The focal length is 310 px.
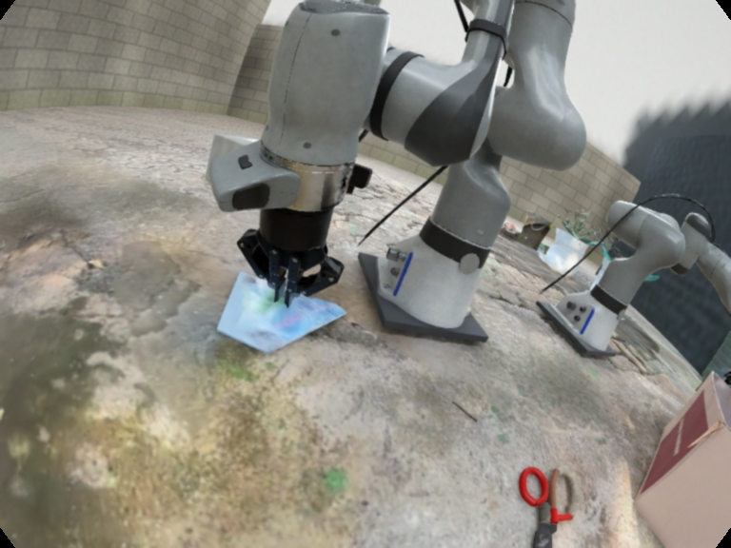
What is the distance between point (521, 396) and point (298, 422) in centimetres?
34.1

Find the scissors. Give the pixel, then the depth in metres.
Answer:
(543, 537), 0.184 metres

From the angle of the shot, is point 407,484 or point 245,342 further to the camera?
point 245,342

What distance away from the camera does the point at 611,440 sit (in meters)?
0.35

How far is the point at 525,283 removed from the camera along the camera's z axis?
1.05 m

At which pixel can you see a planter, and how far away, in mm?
(567, 257), 1622 mm

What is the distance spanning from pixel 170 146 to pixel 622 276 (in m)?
1.73

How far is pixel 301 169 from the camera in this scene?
0.745 ft

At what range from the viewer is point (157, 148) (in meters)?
1.02

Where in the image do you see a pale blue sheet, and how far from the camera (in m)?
(261, 313), 0.381 m

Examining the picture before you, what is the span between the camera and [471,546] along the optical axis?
0.610 feet

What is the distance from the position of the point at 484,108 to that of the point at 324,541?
37.5 centimetres

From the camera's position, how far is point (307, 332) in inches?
15.00

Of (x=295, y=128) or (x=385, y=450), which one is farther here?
(x=385, y=450)

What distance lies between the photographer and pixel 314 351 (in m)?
0.36

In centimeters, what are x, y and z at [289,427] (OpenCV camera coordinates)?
(-7.0, 14.2, 25.4)

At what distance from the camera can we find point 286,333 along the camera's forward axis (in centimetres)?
36.4

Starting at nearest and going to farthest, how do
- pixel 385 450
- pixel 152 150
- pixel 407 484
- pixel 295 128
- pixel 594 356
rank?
pixel 295 128, pixel 407 484, pixel 385 450, pixel 594 356, pixel 152 150

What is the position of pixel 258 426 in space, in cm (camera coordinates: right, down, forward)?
(-9.7, 13.9, 24.4)

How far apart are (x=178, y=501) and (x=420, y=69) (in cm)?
40.4
